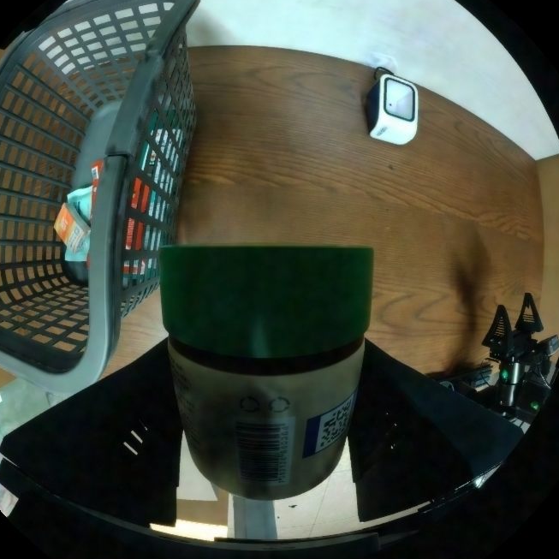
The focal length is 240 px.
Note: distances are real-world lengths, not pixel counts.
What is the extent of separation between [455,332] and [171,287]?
0.640m

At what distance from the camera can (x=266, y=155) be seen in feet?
1.292

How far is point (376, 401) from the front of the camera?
6.8 centimetres

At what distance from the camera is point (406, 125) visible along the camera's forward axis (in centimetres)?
36.0

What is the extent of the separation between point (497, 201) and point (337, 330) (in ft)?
2.549

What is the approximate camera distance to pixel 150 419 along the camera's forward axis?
0.187 feet

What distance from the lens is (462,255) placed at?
1.527 ft

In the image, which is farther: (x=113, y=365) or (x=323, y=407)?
(x=113, y=365)

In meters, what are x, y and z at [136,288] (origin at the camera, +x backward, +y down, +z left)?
(-0.213, 0.010, 0.141)

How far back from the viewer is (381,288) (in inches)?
17.41

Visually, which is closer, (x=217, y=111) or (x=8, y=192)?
(x=8, y=192)

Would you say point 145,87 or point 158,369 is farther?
point 145,87

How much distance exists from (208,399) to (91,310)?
12.0cm

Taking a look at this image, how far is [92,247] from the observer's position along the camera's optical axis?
0.116 meters

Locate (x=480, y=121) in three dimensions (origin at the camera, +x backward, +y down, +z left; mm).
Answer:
(-451, -469, -616)

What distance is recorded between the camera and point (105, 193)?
11.4 cm

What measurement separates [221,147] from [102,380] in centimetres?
42.8
